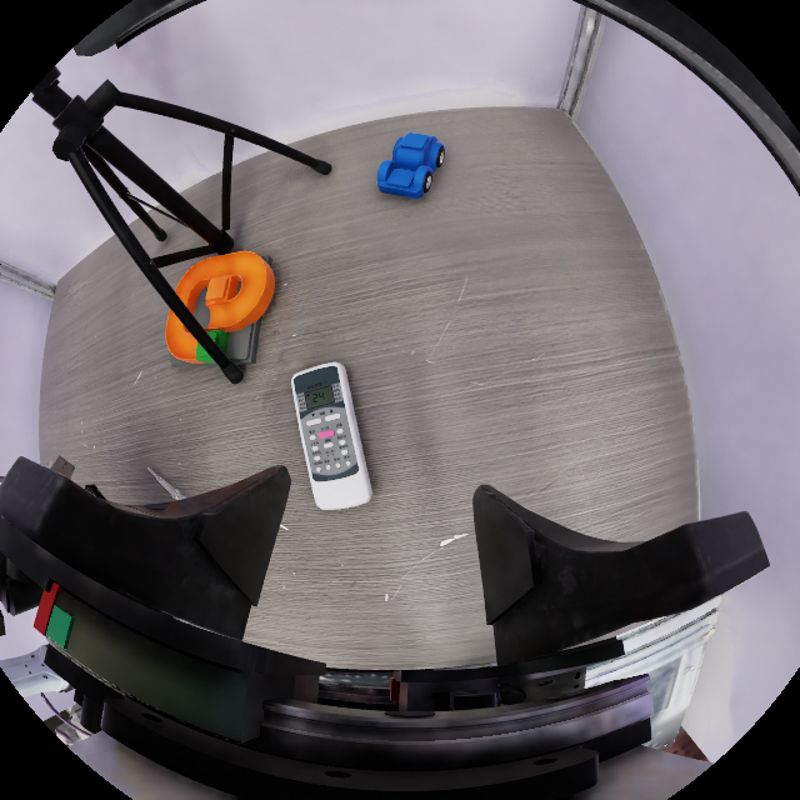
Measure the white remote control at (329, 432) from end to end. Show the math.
Actual size ~ 13.4 cm
Edge pixels: (315, 366), (346, 508)
Size in pixels = sqrt((346 - 315)**2 + (508 - 366)**2) = 145 px
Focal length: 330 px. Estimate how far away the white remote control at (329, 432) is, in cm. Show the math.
Distance = focal length * actual size / size in pixels = 330 * 13.4 / 145 = 30.5 cm
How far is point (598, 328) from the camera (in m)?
0.288
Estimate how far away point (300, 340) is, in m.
0.327
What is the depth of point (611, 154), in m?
0.319
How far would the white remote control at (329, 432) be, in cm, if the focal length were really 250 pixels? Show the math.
Distance = focal length * actual size / size in pixels = 250 * 13.4 / 145 = 23.1 cm
